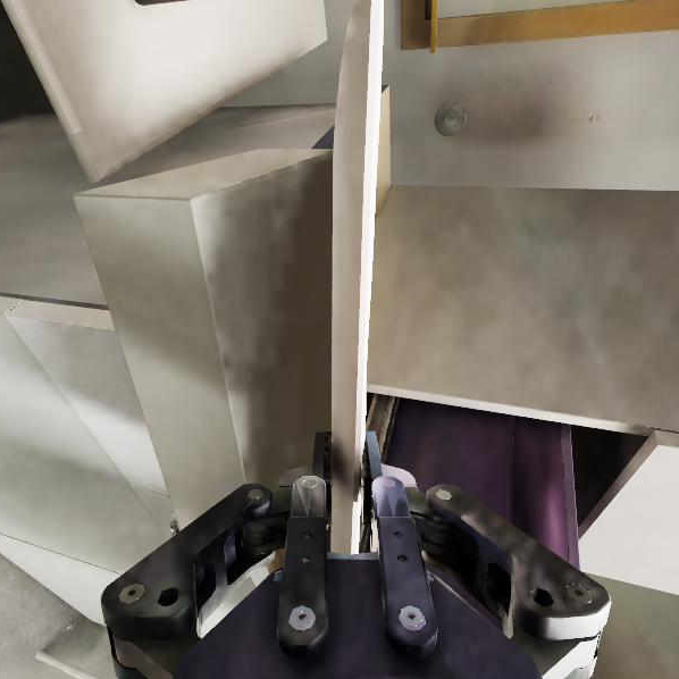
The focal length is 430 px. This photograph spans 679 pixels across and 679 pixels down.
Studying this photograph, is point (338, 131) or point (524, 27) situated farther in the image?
point (524, 27)

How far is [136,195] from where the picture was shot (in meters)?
0.18

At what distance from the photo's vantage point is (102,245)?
0.19 meters

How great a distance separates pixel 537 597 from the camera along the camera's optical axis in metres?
0.11

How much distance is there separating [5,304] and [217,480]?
0.22 meters

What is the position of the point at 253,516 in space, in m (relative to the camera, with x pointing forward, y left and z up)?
(0.143, 0.028, -0.059)

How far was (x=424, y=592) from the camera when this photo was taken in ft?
0.35

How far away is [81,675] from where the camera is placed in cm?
117.1

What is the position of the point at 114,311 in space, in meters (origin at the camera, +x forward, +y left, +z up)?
(0.211, 0.110, 0.014)

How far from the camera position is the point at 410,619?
0.325 feet

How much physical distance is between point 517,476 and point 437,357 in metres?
0.15

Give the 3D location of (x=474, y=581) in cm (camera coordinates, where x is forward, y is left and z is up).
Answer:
(14.1, -4.4, -7.9)

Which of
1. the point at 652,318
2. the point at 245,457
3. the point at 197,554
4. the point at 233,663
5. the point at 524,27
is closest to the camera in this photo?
the point at 233,663

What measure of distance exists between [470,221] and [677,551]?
1.696 ft

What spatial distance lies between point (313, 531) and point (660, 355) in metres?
0.50

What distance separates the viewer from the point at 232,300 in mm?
204

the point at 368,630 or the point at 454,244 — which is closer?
the point at 368,630

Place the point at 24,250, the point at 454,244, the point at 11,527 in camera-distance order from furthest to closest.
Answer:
the point at 11,527
the point at 454,244
the point at 24,250

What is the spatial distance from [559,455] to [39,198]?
0.65m

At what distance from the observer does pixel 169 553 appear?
0.12 meters

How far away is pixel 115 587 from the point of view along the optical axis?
4.39 inches

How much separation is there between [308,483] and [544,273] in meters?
0.54

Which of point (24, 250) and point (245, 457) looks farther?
point (24, 250)
